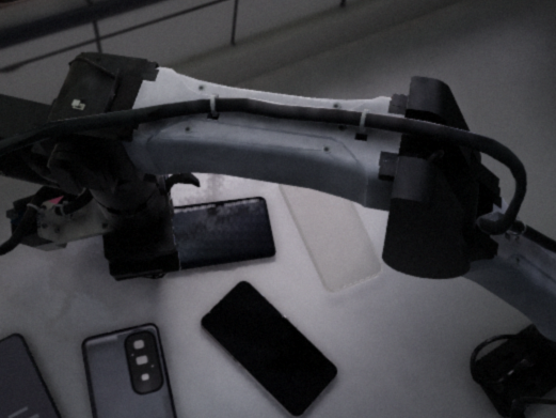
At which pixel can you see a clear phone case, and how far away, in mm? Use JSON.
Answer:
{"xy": [333, 262], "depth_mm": 702}

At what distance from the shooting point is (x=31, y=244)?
0.59m

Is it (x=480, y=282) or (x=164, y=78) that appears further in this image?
(x=480, y=282)

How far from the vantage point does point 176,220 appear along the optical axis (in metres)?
0.69

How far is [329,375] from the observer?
2.112 ft

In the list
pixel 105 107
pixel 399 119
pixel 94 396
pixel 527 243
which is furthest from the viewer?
pixel 94 396

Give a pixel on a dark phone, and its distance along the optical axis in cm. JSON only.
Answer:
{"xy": [224, 220], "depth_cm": 69.7}

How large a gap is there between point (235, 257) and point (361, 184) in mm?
316

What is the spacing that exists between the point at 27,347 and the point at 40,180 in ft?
0.68

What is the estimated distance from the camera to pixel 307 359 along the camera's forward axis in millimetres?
648

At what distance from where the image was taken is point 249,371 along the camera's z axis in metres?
0.64

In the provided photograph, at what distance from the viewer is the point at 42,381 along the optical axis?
0.61 m

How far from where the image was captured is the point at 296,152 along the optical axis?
15.38 inches

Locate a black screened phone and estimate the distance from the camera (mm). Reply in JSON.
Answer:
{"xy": [275, 361], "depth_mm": 642}

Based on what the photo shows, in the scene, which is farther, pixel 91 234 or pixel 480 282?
pixel 91 234

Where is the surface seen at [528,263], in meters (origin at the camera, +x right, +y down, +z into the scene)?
(0.200, 0.044, 0.482)

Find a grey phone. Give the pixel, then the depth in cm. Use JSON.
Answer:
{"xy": [22, 397], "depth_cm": 59.8}

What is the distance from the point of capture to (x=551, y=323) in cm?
54.7

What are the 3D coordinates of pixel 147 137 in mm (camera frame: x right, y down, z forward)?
(-84, -46, 403)

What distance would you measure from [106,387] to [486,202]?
1.337ft

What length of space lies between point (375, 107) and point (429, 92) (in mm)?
36
